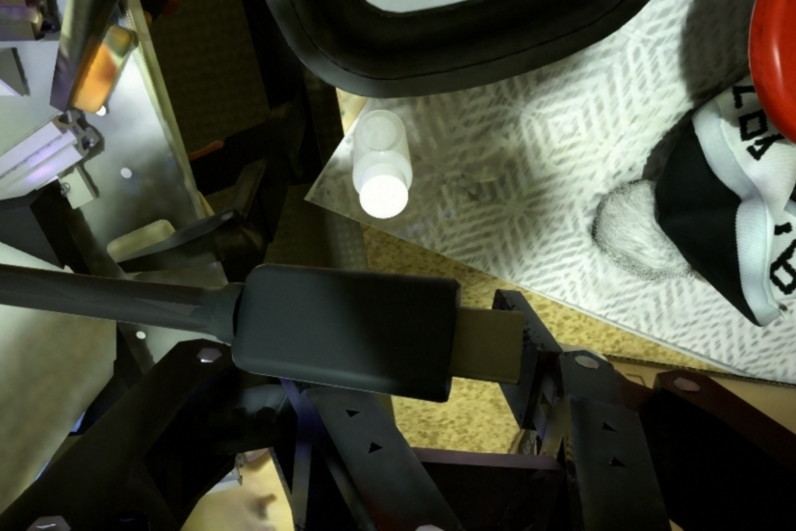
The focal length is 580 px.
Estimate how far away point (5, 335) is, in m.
0.309
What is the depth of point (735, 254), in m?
0.310
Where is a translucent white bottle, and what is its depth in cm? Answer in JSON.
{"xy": [382, 136], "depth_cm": 33.4}
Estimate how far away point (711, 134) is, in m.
0.336
